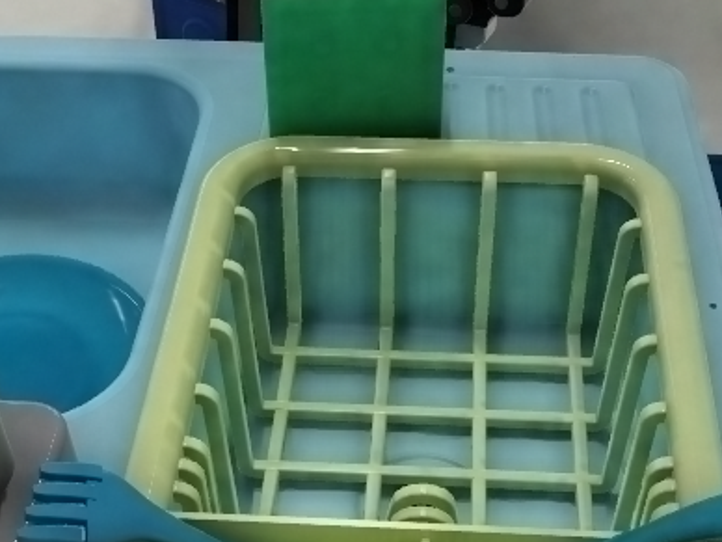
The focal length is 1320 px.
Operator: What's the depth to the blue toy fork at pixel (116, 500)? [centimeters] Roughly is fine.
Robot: 29 cm
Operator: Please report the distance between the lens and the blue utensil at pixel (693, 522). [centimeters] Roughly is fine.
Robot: 28 cm
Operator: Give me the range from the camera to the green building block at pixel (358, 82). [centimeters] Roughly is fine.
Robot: 41 cm
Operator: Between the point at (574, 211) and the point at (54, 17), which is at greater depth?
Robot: the point at (54, 17)
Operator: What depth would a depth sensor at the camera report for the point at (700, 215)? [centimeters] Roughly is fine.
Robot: 40 cm
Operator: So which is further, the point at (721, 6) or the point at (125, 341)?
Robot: the point at (721, 6)
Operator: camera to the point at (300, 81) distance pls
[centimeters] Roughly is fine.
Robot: 40 cm
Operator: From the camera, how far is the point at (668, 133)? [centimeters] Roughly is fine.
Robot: 43 cm
